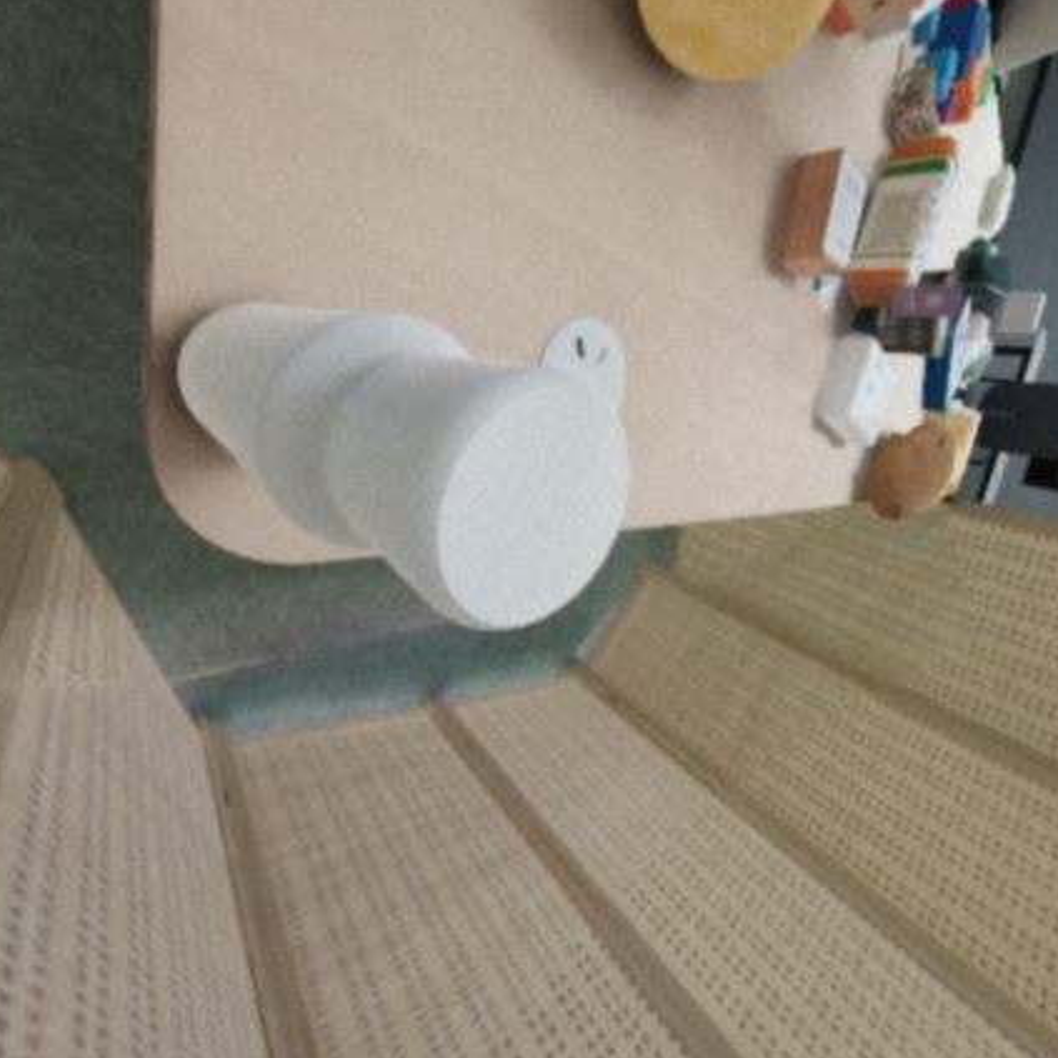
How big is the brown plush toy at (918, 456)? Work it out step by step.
True span: about 18.5 cm
Opposite edges: (887, 518), (936, 422)
Apparent span = sqrt((936 - 887)^2 + (518 - 422)^2) = 108 px
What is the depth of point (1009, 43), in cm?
67.0
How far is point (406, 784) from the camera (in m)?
0.92
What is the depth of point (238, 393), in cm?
8.8
